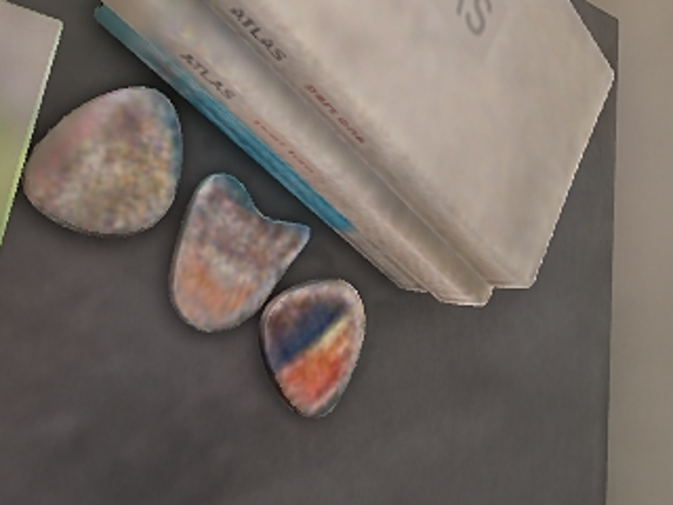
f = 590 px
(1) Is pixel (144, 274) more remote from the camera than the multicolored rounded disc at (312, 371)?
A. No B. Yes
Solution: A
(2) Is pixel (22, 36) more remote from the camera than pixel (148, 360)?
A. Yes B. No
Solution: B
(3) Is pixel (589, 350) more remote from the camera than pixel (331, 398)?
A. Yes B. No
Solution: A
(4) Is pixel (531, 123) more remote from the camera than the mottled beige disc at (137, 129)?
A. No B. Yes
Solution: B
